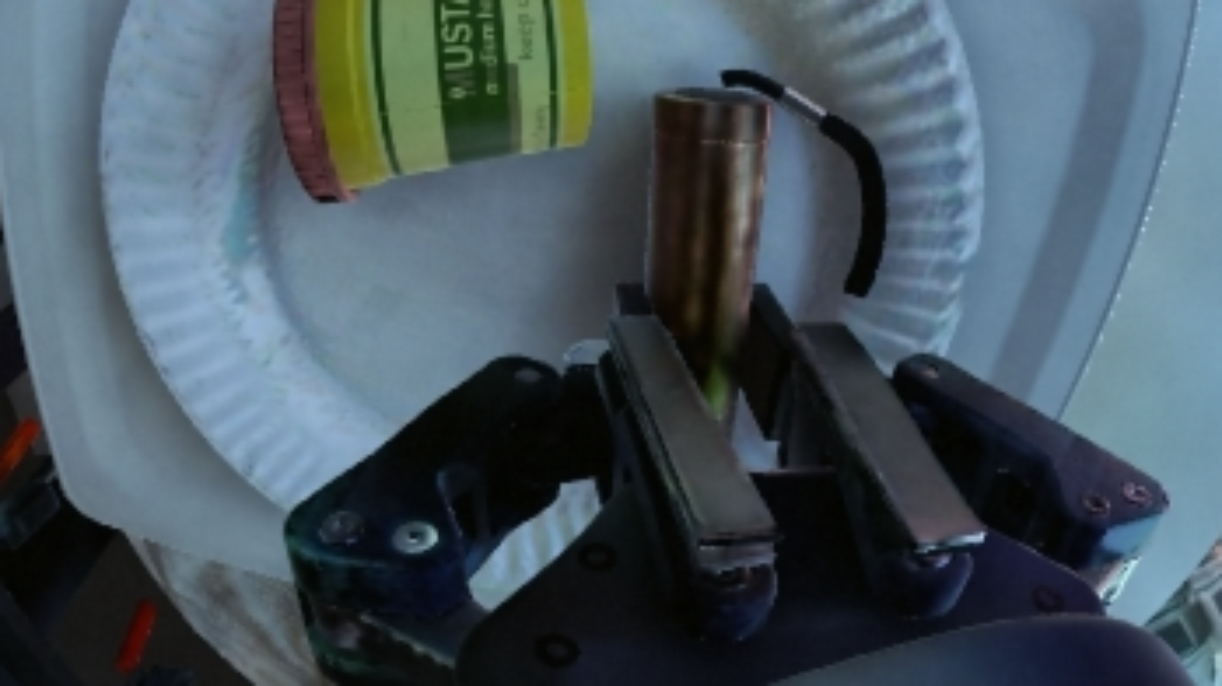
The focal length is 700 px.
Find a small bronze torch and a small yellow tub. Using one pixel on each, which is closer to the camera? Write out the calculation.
Small bronze torch: pixel (709, 278), depth ≈ 14.4 cm
Small yellow tub: pixel (481, 43), depth ≈ 11.6 cm
Compare the depths: 11.6 < 14.4
Closer: small yellow tub
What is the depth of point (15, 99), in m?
0.16
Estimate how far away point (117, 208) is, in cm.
15.7
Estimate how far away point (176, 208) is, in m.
0.16
